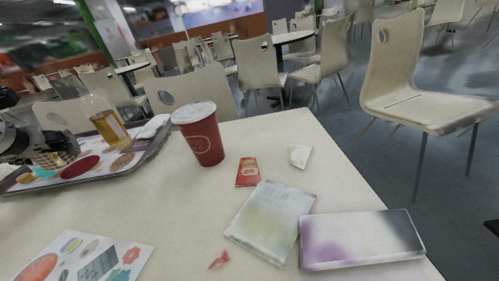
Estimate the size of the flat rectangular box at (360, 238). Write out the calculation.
Physical span ≈ 13.3 cm
Edge pixels: (300, 243), (419, 235)
Apparent span = √((419 - 300)² + (243 - 235)²) = 119 px
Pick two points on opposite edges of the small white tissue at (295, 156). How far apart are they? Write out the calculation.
Physical span ≈ 3.7 cm
Edge pixels: (289, 156), (308, 158)
Apparent span = √((308 - 289)² + (158 - 156)²) = 19 px
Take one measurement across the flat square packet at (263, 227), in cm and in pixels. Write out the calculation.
Physical span ≈ 11.6 cm
Edge pixels: (252, 251), (285, 185)
Apparent span = √((285 - 252)² + (251 - 185)²) = 74 px
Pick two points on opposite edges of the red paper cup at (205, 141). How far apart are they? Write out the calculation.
Physical span ≈ 6.6 cm
Edge pixels: (189, 147), (220, 136)
Apparent span = √((220 - 189)² + (147 - 136)²) = 33 px
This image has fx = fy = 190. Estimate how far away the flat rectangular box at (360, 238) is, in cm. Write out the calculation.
Distance from the camera = focal length · physical span / apparent span = 190 · 13.3 / 119 = 21.2 cm
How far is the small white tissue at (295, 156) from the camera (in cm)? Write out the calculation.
Distance from the camera = focal length · physical span / apparent span = 190 · 3.7 / 19 = 37.0 cm
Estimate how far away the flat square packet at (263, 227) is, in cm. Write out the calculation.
Distance from the camera = focal length · physical span / apparent span = 190 · 11.6 / 74 = 29.8 cm
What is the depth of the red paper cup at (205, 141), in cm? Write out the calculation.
Distance from the camera = focal length · physical span / apparent span = 190 · 6.6 / 33 = 38.0 cm
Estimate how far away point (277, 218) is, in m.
0.268
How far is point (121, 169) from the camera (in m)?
0.457
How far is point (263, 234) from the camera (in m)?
0.253
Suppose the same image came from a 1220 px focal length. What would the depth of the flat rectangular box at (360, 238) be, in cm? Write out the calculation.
Distance from the camera = focal length · physical span / apparent span = 1220 · 13.3 / 119 = 136.4 cm
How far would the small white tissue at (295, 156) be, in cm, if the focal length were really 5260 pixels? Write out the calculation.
Distance from the camera = focal length · physical span / apparent span = 5260 · 3.7 / 19 = 1024.3 cm
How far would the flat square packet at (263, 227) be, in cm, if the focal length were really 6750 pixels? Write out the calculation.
Distance from the camera = focal length · physical span / apparent span = 6750 · 11.6 / 74 = 1058.1 cm
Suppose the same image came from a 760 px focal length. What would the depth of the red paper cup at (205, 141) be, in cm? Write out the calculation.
Distance from the camera = focal length · physical span / apparent span = 760 · 6.6 / 33 = 152.0 cm
